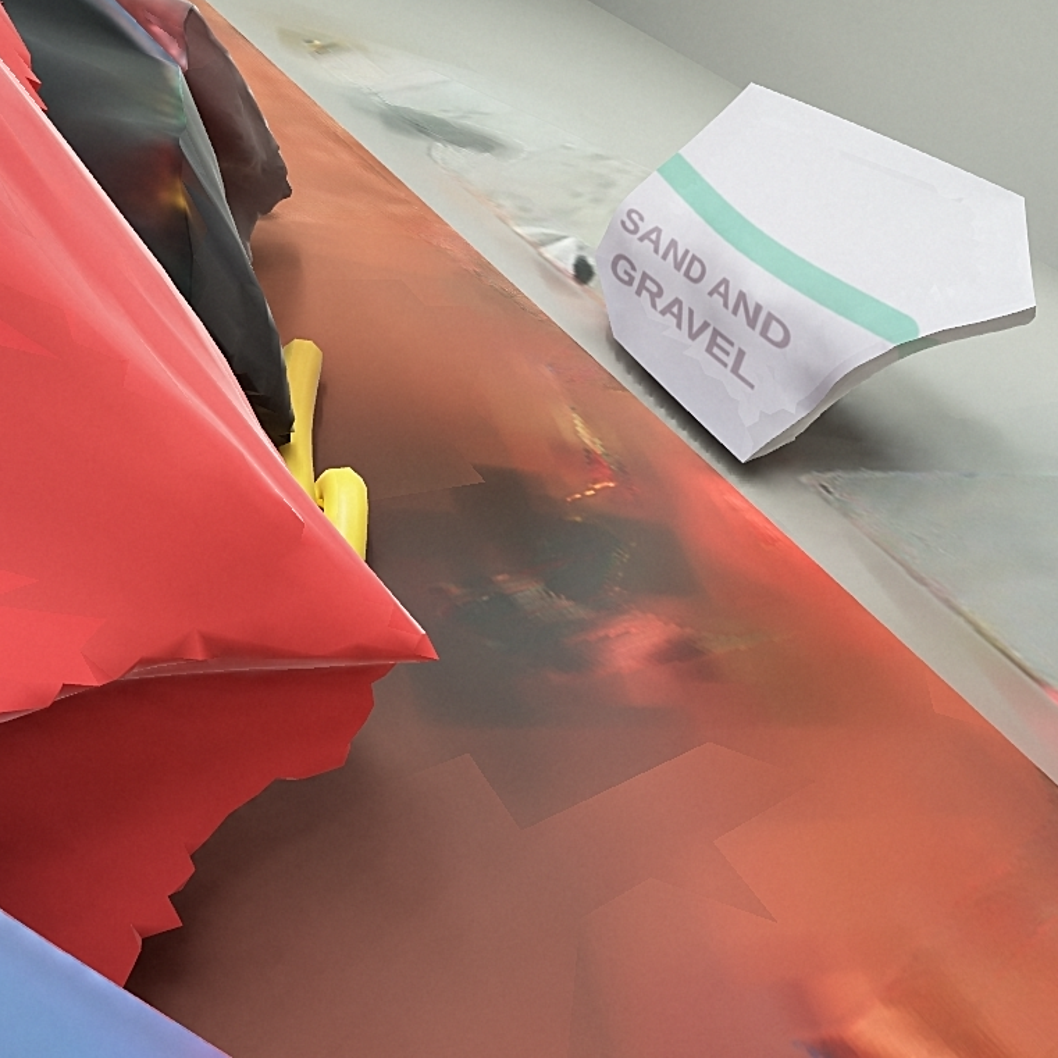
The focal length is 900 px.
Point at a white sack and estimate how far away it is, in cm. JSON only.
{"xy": [780, 274], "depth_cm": 86.6}
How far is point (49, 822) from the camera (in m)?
0.139
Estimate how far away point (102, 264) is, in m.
0.133
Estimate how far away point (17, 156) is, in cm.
12.5
